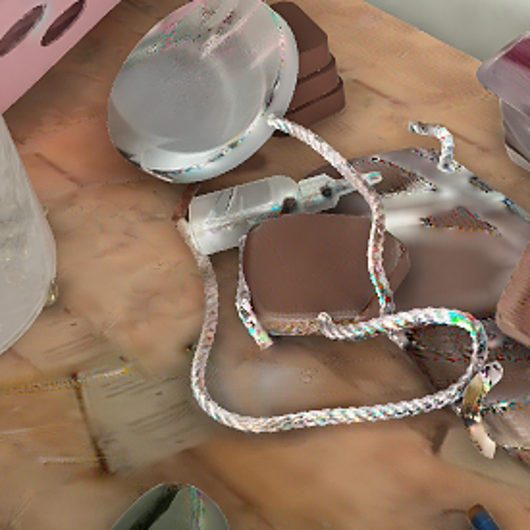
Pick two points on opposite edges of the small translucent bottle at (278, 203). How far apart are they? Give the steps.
Real span ~ 7.2 cm
Edge pixels: (189, 229), (335, 187)
Span in pixels = sqrt((335 - 189)**2 + (229 - 187)**2) = 152 px
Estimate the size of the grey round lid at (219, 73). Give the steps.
Real span ~ 10.8 cm
Edge pixels: (130, 163), (278, 15)
Span in pixels = sqrt((278 - 130)**2 + (163 - 15)**2) = 209 px
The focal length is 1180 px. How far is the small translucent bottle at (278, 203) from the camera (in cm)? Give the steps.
Distance from the camera = focal length * real span / span in pixels = 1180 * 7.2 / 152 = 55.9 cm
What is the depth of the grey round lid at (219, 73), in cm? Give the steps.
Distance from the camera = focal length * real span / span in pixels = 1180 * 10.8 / 209 = 61.0 cm
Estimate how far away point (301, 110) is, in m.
0.627
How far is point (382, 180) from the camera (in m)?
0.598
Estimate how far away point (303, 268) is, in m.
0.535
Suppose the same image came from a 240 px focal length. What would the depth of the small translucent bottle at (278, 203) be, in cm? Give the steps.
Distance from the camera = focal length * real span / span in pixels = 240 * 7.2 / 152 = 11.4 cm
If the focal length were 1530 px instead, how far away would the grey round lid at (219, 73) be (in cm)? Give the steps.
Distance from the camera = focal length * real span / span in pixels = 1530 * 10.8 / 209 = 79.1 cm
